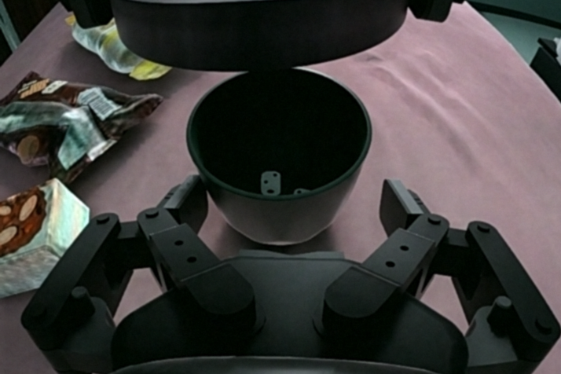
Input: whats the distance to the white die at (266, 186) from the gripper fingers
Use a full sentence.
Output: Distance from the claw tips to the white die at (266, 186) is estimated at 2.4 cm.
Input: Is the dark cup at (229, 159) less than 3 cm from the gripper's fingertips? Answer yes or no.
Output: No
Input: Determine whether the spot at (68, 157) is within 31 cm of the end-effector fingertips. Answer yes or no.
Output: Yes
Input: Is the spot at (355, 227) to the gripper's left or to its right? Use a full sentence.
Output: To reach the spot at (355, 227), the hand has to go right.
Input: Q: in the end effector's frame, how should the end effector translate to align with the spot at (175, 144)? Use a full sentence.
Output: To center the spot at (175, 144) on the tool axis, the gripper moves 8.5 cm left and 0.7 cm up.
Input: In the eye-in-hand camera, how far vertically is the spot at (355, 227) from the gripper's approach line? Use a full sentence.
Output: In the wrist view, the vertical jog that puts the tool tip in line with the spot at (355, 227) is 2.9 cm down.
